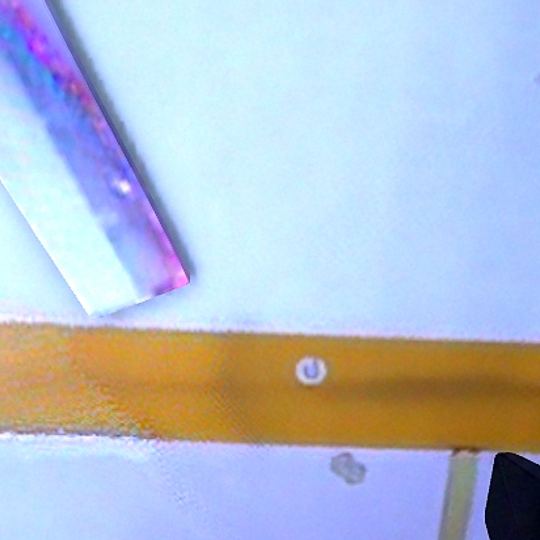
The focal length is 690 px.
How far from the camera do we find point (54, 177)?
0.242m

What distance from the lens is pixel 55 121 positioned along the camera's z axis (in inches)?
9.24

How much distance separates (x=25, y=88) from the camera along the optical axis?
9.05 inches

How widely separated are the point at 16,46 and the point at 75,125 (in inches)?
1.20

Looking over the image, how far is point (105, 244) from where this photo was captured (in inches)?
9.97

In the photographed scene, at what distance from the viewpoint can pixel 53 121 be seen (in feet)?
0.770

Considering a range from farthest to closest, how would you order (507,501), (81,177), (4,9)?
(81,177) → (4,9) → (507,501)

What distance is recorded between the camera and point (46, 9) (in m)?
0.221

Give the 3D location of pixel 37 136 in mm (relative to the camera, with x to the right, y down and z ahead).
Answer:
(-81, -46, 237)

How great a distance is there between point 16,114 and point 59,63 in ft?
0.077

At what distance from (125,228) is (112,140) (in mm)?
32

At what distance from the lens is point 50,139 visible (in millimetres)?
237

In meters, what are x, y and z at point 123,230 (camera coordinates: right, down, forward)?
(-0.054, -0.015, 0.251)

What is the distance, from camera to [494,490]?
113 mm

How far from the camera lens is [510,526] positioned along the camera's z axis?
0.107 m

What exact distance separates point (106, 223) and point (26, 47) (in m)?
0.064

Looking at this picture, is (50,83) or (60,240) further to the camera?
(60,240)

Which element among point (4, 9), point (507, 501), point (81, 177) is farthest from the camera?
point (81, 177)

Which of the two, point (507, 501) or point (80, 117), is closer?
point (507, 501)

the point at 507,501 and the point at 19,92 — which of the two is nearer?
the point at 507,501

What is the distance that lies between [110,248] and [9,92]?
6.4cm

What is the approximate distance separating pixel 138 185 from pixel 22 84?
5.0cm

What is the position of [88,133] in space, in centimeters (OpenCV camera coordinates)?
(-6.3, -4.7, 23.7)
